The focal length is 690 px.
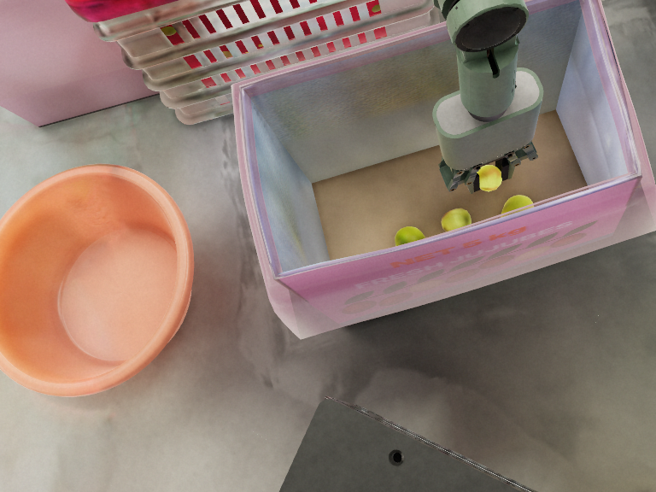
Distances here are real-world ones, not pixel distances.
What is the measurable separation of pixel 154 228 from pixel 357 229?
0.280 metres

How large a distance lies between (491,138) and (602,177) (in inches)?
6.34

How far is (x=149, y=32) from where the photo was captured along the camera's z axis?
77.4cm

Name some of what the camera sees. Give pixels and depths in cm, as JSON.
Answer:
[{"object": "orange basin", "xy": [89, 286], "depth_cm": 93.0}]

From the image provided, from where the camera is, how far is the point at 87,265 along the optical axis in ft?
3.083

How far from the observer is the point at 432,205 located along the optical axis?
0.855 metres

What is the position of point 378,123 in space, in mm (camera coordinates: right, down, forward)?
(58, -141, 787)

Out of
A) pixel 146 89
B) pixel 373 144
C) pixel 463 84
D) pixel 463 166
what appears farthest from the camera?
pixel 146 89

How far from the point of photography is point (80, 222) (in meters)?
0.922

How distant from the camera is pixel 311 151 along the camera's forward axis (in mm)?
818

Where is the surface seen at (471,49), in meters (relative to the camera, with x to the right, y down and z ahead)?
(0.106, -0.146, 0.507)

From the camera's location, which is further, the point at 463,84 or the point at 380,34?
the point at 380,34

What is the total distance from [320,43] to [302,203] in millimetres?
198

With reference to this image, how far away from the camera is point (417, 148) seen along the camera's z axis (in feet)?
2.855

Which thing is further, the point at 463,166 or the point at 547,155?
the point at 547,155

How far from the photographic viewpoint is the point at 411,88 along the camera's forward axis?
0.729 meters

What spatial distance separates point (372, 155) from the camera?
33.99 inches

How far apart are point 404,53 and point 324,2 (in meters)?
0.163
